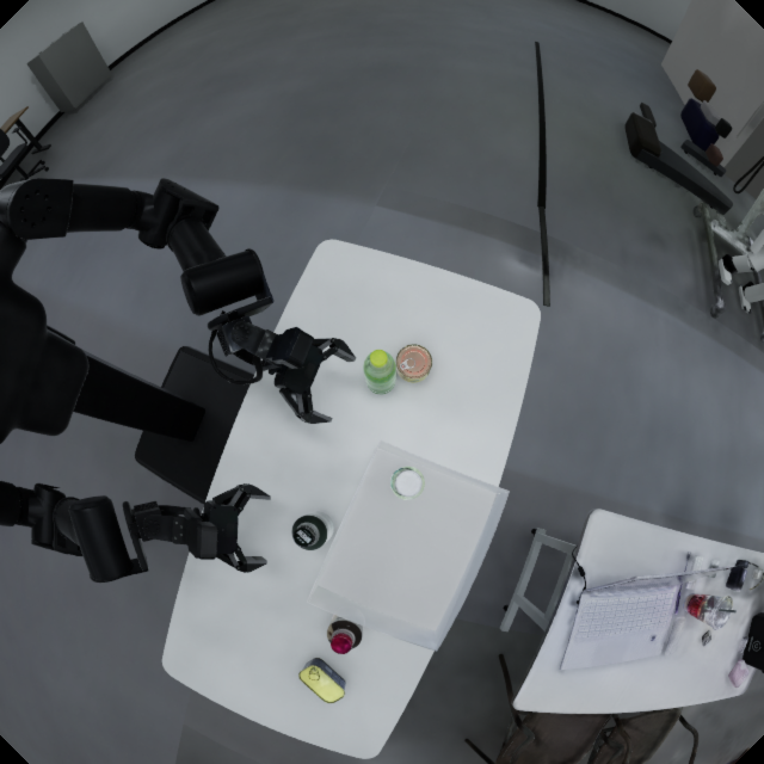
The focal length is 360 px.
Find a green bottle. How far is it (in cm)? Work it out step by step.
Position in the image: (376, 379)
Endpoints: (364, 372), (396, 372)
Size in pixels = 396 - 364 = 32 px
Actual size: about 5.7 cm
Distance from the camera = focal length * actual size / size in pixels = 360 * 5.7 / 32 = 64.1 cm
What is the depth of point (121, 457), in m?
1.505
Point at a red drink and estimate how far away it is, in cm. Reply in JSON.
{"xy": [703, 605], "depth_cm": 56.3}
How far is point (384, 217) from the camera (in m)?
1.807
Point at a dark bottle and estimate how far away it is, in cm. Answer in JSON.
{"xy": [325, 524], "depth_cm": 59.9}
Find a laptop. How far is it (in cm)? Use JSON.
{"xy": [644, 603], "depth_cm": 66.0}
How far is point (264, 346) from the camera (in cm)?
48.8
